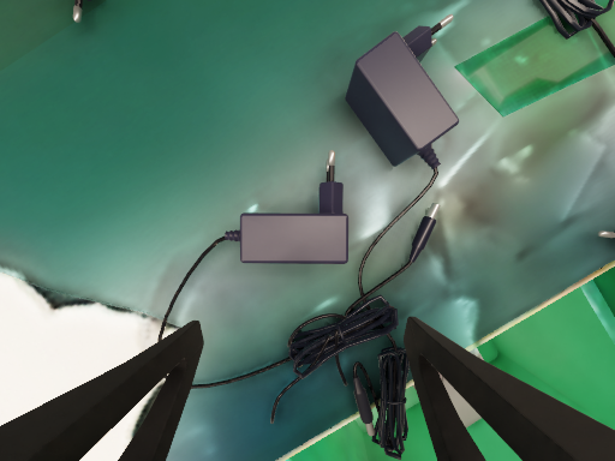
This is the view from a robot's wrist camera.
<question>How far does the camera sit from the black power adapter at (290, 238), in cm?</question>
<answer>approx. 13.8 centimeters</answer>
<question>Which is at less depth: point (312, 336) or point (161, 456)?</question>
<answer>point (161, 456)</answer>
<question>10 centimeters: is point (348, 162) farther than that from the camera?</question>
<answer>yep</answer>
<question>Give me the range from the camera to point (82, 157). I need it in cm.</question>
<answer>approx. 17.9 centimeters</answer>
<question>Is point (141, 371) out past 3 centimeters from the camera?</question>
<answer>yep</answer>
